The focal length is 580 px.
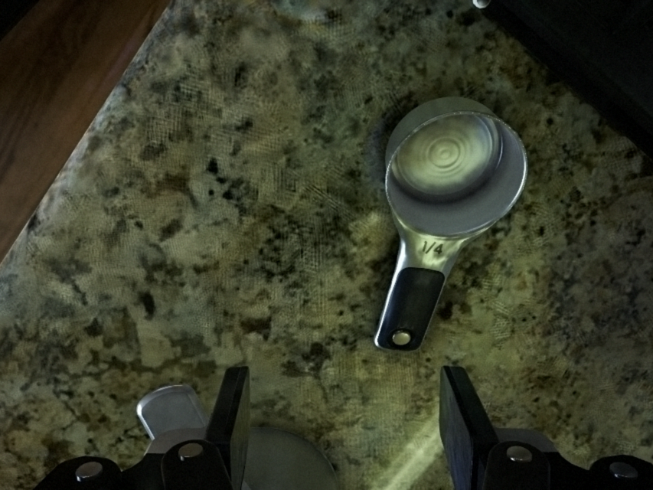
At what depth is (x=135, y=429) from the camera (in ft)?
0.977

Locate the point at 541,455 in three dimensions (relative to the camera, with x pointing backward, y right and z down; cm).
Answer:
(-11.7, 4.3, 4.2)

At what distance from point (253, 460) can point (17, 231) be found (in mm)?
1071

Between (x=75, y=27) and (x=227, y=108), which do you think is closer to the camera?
(x=227, y=108)

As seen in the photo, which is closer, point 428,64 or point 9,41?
point 428,64

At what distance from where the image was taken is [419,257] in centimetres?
26.3

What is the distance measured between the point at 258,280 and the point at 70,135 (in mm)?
989

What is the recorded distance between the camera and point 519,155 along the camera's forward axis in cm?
24.2

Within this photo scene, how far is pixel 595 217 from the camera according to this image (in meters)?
0.288

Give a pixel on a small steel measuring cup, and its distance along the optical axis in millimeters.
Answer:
(444, 194), 275 millimeters

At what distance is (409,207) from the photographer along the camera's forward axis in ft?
0.873

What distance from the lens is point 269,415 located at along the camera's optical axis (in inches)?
11.91

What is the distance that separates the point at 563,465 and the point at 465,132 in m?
0.167

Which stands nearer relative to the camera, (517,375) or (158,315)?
(158,315)

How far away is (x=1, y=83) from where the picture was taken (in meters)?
1.085

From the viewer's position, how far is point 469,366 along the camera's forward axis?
30.5cm

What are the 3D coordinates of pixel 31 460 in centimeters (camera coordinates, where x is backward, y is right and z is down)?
(-29.7, -15.3, 11.2)

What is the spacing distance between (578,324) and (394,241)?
110 mm
